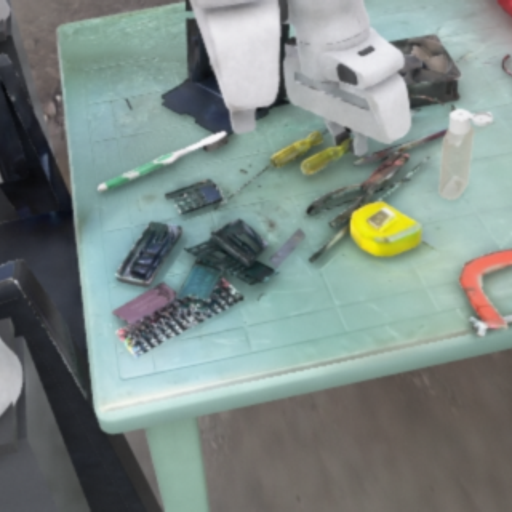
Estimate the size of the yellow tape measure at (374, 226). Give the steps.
True size ≈ 7.5 cm
Edges: (353, 213), (410, 248)
Apparent size = sqrt((410 - 353)^2 + (248 - 213)^2) = 67 px
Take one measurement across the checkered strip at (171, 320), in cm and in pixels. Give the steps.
True size ≈ 13.8 cm
Edges: (125, 345), (235, 288)
Apparent size = sqrt((235 - 125)^2 + (345 - 288)^2) = 124 px
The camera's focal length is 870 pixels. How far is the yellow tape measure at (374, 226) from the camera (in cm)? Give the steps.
Depth = focal length * true size / apparent size = 870 * 7.5 / 67 = 97.4 cm
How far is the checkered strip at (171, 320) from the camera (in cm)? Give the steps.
Depth = focal length * true size / apparent size = 870 * 13.8 / 124 = 96.8 cm
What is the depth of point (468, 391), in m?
1.708
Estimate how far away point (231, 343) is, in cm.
91.4
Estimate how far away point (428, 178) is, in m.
1.081
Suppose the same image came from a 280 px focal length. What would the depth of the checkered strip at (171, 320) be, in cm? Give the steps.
Depth = focal length * true size / apparent size = 280 * 13.8 / 124 = 31.2 cm
